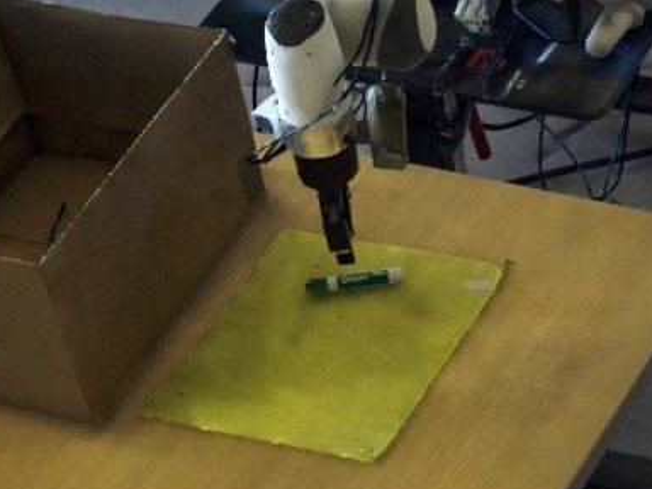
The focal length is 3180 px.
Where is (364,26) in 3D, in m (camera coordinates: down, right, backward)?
(-0.252, 0.044, -3.670)

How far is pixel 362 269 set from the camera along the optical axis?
3903 mm

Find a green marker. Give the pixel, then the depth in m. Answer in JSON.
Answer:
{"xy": [362, 279], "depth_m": 3.863}

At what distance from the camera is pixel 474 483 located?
3.581 m

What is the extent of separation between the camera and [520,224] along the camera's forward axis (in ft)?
12.866

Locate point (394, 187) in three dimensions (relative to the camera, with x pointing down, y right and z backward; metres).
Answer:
(-0.072, 0.087, -4.023)

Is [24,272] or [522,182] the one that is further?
[522,182]

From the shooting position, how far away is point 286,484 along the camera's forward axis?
363.2cm

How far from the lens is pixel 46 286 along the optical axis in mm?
3618

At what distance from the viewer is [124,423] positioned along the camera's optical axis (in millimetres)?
3762

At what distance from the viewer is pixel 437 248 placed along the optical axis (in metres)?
3.914

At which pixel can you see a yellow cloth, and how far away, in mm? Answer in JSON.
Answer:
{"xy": [343, 369], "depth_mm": 3765}

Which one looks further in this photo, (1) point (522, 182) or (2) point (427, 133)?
(1) point (522, 182)

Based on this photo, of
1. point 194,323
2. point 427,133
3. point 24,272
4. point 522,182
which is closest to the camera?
point 24,272

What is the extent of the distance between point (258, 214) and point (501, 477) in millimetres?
609

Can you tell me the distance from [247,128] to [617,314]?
0.544 metres

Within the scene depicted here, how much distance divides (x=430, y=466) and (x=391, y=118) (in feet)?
1.381

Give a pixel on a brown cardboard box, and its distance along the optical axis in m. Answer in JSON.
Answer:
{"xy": [77, 102], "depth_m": 4.092}

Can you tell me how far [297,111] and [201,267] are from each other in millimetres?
342

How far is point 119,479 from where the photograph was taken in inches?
145.16
